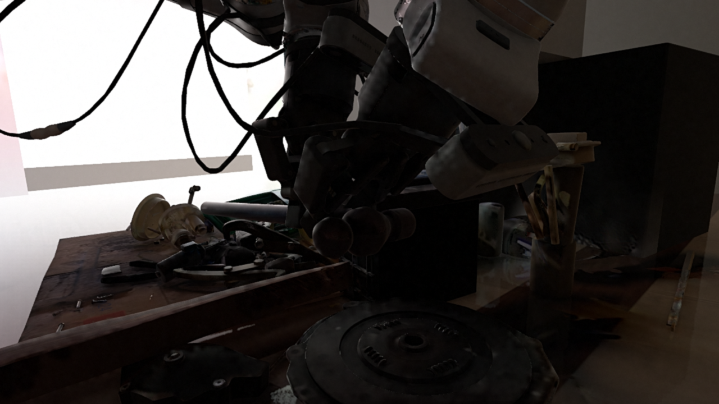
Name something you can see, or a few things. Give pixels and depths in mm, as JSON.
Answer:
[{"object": "brown wooden block", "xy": [135, 339], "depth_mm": 383}, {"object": "ball peen hammer", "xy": [358, 239], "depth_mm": 311}, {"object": "tall brownish cylinder", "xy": [567, 168], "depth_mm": 537}]

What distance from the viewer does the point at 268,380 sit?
15.51 inches

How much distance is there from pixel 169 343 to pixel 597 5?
6.662ft

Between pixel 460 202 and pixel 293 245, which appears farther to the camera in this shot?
pixel 293 245

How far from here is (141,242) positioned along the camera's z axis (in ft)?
2.999

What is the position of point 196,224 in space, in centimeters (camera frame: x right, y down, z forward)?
(-36.7, 5.1, 85.7)

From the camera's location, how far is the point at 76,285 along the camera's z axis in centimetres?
64.8

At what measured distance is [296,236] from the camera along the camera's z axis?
3.067 ft

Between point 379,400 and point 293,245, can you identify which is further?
point 293,245

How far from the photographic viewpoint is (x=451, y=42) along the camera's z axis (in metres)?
0.174

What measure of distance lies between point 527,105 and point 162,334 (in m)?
0.403

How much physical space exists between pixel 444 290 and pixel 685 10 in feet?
5.532

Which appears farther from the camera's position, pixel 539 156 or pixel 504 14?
pixel 539 156

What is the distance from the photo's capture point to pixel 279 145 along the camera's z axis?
347 millimetres

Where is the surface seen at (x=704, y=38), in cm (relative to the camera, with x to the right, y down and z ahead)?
(131.0, -62.1, 144.2)

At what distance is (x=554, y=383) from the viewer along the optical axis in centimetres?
32.9

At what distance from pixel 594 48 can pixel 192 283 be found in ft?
6.152

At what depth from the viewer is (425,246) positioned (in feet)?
1.772
